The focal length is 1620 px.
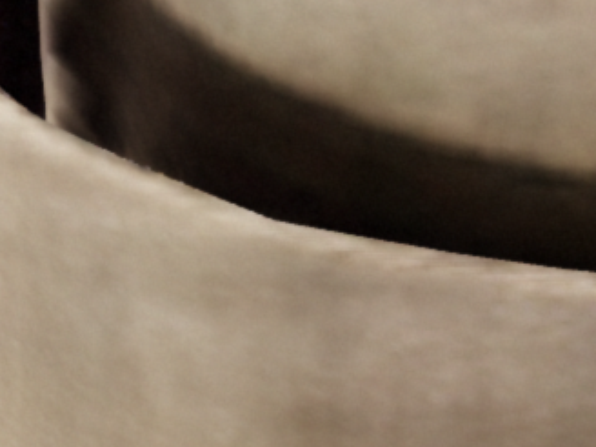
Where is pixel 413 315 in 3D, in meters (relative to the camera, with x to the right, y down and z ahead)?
(0.004, 0.003, 0.056)

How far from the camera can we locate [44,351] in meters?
0.07

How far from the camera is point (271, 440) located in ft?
0.21

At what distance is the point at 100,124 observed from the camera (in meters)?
0.08

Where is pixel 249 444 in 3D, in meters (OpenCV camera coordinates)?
(-0.002, 0.009, 0.063)

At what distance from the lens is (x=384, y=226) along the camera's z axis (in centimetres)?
6.4

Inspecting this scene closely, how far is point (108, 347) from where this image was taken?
6.3cm

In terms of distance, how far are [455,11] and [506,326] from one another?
0.038ft

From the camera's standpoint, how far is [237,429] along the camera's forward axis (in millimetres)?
63

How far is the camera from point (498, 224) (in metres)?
0.06

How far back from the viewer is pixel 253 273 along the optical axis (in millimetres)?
56

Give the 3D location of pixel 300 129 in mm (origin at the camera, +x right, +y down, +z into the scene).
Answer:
(0, -4, 64)

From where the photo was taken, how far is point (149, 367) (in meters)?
0.06
